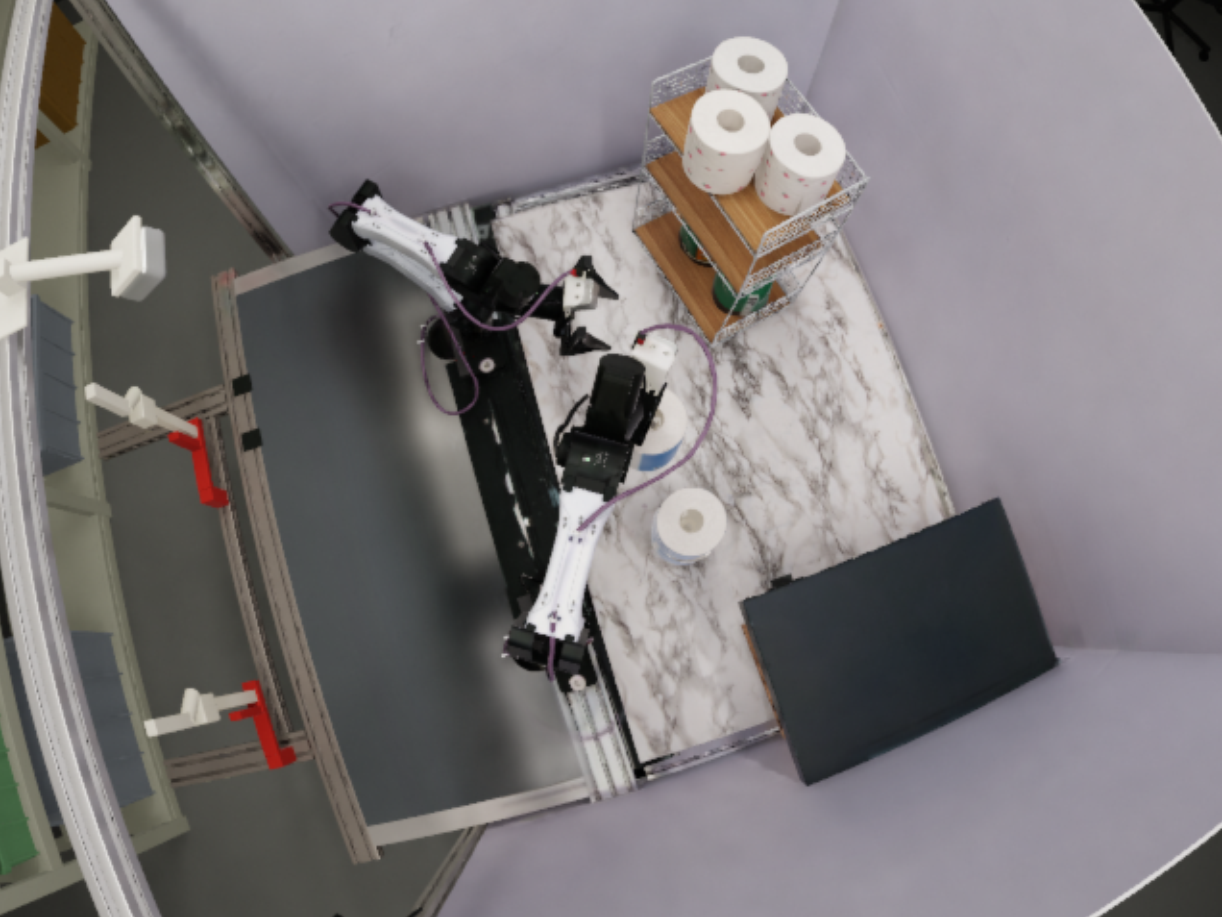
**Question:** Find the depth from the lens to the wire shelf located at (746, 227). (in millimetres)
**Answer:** 1078 mm.

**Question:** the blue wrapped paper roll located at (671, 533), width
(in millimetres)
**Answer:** 120 mm.

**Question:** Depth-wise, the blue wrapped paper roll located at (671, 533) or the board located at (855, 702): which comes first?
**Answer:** The board.

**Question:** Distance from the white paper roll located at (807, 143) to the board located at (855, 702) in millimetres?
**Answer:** 804 mm.

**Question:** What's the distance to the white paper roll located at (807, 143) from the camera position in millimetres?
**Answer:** 1017 mm.

